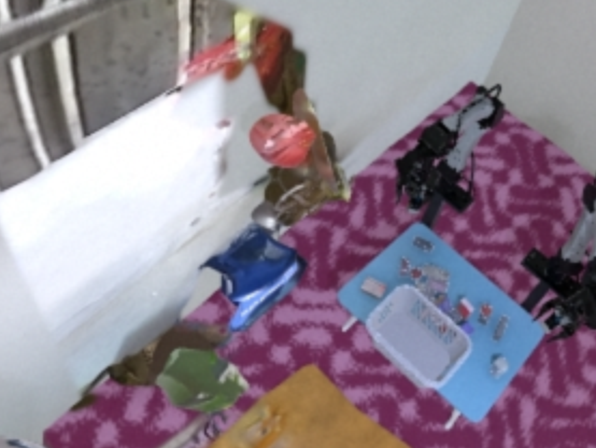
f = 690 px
How far into the scene is the blue shopping bag @ (x=246, y=285), counting from the camera?
A) 1.16m B) 0.59m C) 2.28m D) 0.30m
C
How far away from the viewer does the white plastic basket @ (x=396, y=341) sit?
A) 4.13m B) 2.14m
B
Guess how far the green bag @ (x=186, y=388) is from the lens.
A) 0.48m B) 2.00m C) 0.23m D) 0.98m
B
